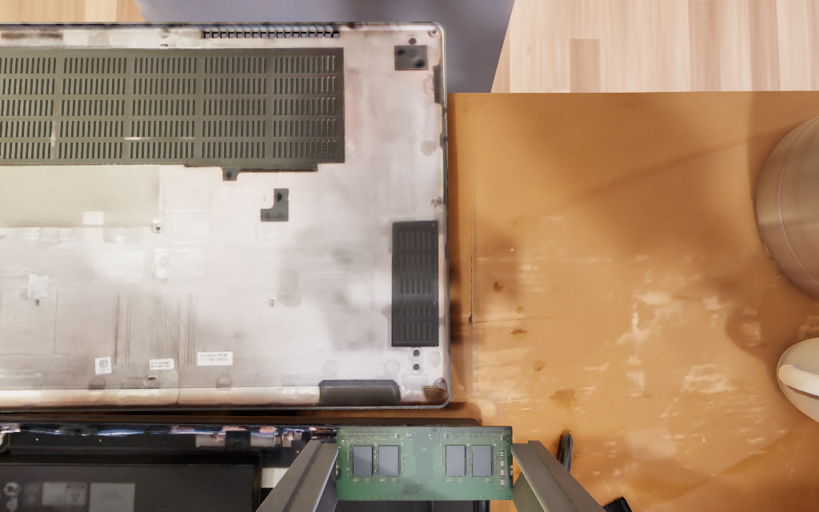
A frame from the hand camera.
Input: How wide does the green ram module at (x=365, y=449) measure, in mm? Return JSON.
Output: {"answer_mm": 29}
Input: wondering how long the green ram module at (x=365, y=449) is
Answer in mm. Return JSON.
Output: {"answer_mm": 71}
